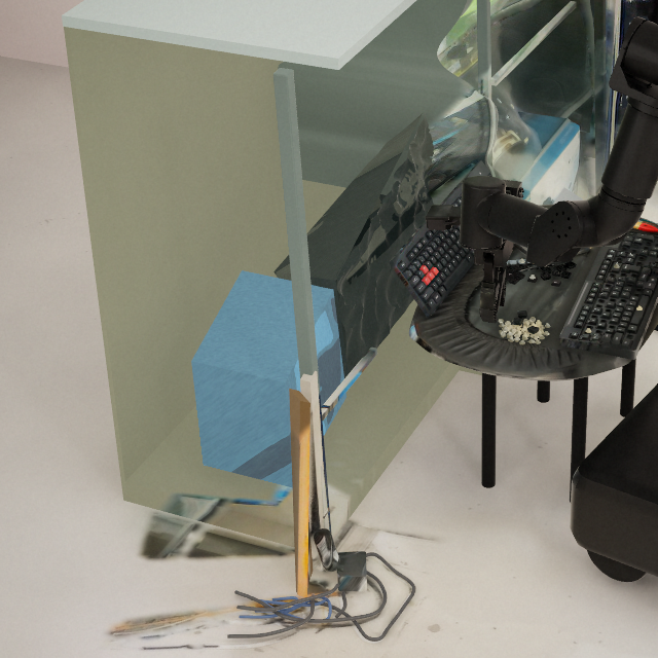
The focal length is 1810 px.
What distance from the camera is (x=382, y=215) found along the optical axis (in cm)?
360.7

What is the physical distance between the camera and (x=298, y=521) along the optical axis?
3283mm

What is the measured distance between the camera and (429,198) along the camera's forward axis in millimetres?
3805

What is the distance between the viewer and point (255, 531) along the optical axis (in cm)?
352.1

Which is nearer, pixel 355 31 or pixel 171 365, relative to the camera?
pixel 355 31

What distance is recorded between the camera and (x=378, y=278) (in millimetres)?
3648

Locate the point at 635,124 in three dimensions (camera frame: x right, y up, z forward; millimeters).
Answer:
(477, 318, 2816)

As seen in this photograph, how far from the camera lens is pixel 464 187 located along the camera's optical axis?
10.244ft

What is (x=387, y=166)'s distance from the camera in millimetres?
3700

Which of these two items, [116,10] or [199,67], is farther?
[199,67]

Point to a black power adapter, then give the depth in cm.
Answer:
(351,573), 336.9 cm

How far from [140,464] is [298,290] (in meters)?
0.716

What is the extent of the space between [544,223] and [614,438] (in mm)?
565

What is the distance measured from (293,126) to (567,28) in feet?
5.409

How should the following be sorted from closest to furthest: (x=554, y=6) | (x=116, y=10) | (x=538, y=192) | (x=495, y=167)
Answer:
1. (x=116, y=10)
2. (x=495, y=167)
3. (x=538, y=192)
4. (x=554, y=6)

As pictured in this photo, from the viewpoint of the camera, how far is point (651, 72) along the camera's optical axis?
109.66 inches

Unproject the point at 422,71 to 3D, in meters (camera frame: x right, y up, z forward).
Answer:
(0.196, 0.542, 3.808)

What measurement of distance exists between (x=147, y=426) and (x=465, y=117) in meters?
0.899
